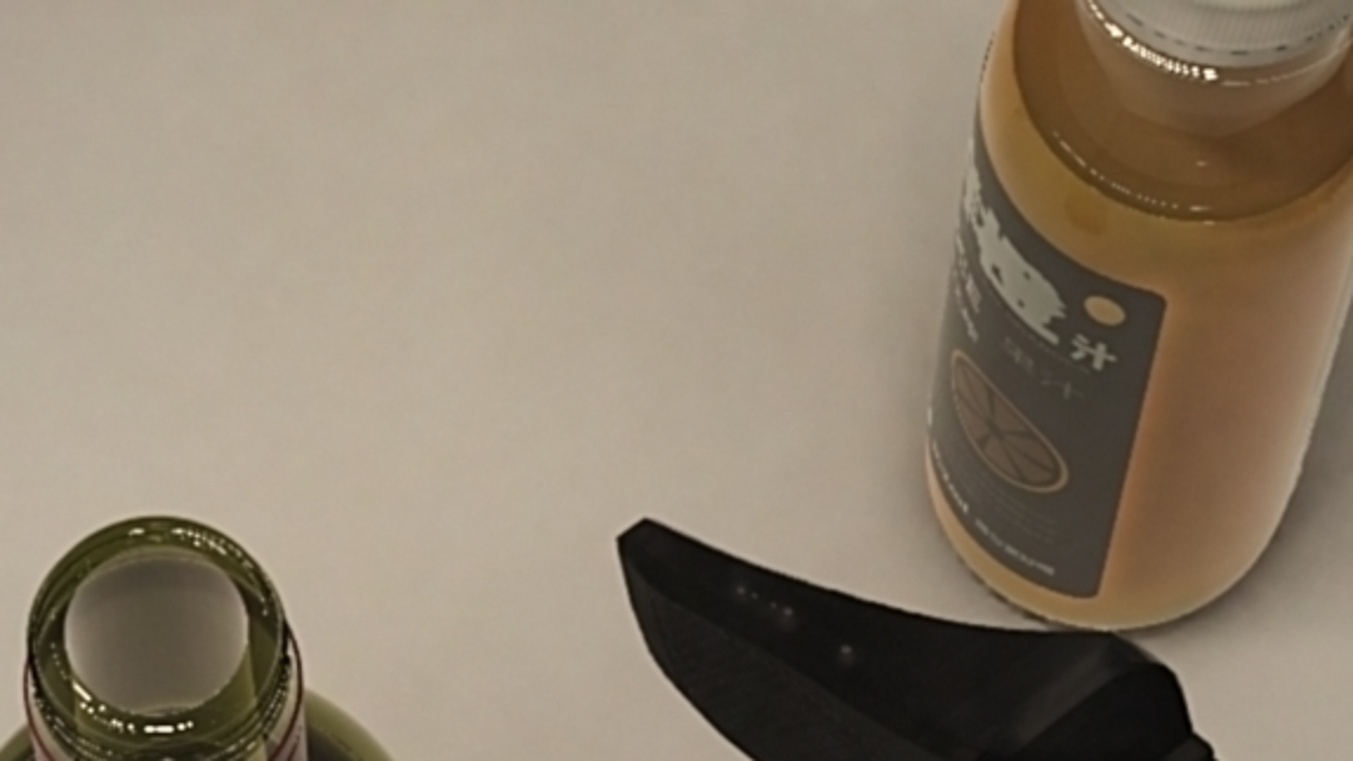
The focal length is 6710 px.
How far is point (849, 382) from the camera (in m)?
0.973
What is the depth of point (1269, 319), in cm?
85.5
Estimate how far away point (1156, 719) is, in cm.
69.1
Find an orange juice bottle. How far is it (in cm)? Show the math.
Pixel: (1071, 356)
Edge pixels: (950, 267), (1340, 331)
Size in the image = √((1340 - 950)² + (331 - 267)²) = 395 px
Real size ≈ 5.2 cm
Distance from the camera = focal length × real size / size in the image = 6710 × 5.2 / 395 = 88.3 cm
